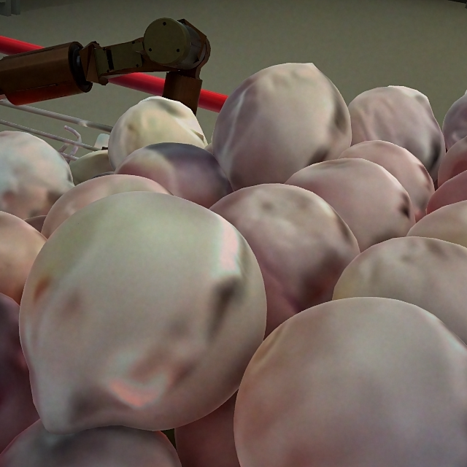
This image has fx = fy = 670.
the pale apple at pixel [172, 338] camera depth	23.7 cm
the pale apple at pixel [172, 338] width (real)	9.6 cm
